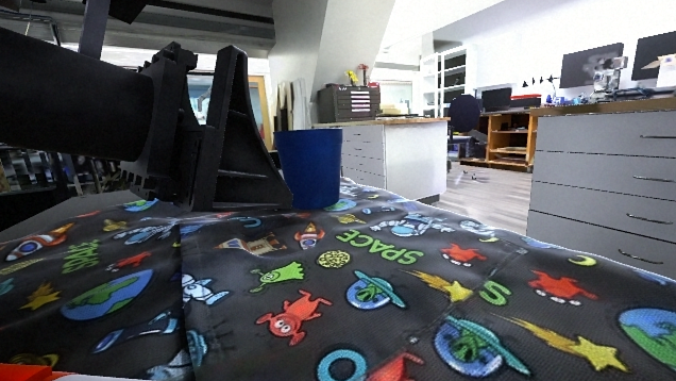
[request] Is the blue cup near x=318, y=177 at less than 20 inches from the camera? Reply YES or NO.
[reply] YES
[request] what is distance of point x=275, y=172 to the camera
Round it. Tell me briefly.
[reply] 8 inches.
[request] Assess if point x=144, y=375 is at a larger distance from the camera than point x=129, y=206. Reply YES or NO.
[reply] NO
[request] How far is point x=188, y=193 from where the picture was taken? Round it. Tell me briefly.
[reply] 6 inches from the camera.
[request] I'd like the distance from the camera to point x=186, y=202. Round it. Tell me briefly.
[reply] Somewhere near 6 inches.
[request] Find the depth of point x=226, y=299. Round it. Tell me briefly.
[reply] 5 inches.
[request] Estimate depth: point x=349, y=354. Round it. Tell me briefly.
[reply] Roughly 4 inches.
